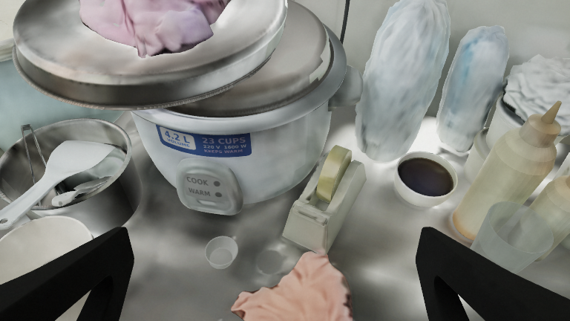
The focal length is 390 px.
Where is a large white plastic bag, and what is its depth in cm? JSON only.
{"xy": [401, 92], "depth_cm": 62.4}
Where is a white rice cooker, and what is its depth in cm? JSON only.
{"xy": [245, 145], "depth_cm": 53.9}
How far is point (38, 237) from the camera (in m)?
0.56
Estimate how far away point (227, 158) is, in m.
0.56
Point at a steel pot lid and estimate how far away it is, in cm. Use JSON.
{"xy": [59, 38], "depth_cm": 49.2}
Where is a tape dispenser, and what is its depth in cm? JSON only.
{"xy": [345, 183], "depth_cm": 64.4}
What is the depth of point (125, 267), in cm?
11.6
